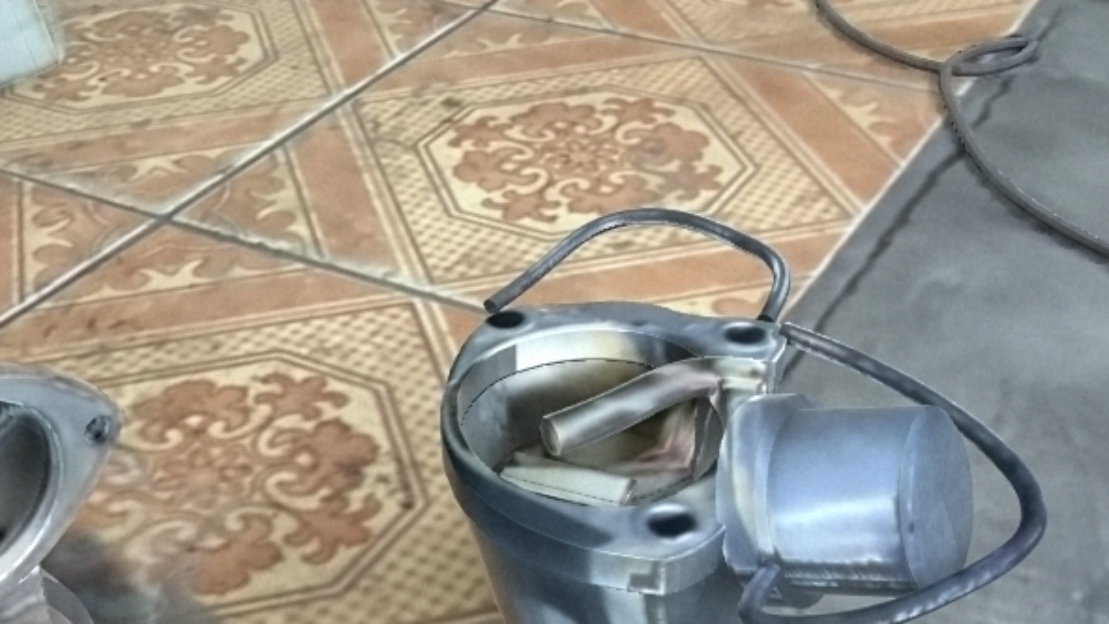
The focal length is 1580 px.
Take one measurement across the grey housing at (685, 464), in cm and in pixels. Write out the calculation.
Physical size ≈ 13.3 cm
Opposite edges: (489, 582), (869, 354)
Apparent size = sqrt((869 - 489)^2 + (582 - 354)^2) = 443 px
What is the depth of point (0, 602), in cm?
36.3
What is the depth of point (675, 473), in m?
0.489
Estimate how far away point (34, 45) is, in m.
0.925
